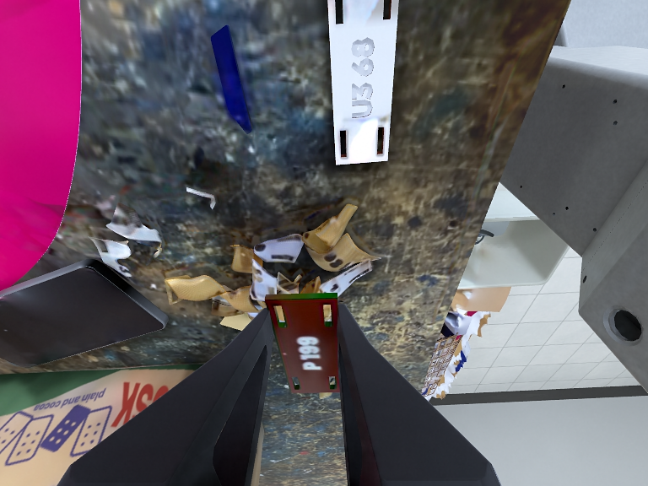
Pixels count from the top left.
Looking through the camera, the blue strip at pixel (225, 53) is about 0.13 m away.
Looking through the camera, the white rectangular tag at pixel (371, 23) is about 0.12 m away.
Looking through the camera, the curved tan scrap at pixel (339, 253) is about 0.19 m away.
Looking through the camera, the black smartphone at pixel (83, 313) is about 0.22 m away.
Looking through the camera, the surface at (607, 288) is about 0.25 m away.
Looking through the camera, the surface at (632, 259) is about 0.23 m away.
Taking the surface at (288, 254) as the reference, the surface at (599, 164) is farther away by 0.12 m.
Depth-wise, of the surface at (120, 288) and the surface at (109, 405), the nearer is the surface at (120, 288).
